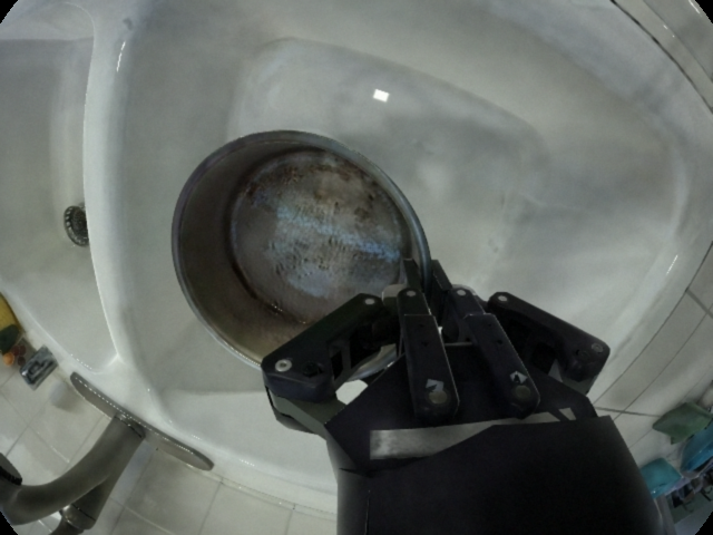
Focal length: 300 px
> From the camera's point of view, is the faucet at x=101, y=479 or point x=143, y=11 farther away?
The faucet at x=101, y=479.
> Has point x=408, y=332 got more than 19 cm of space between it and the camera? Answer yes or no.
No.
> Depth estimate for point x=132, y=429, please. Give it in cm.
27.0 cm.
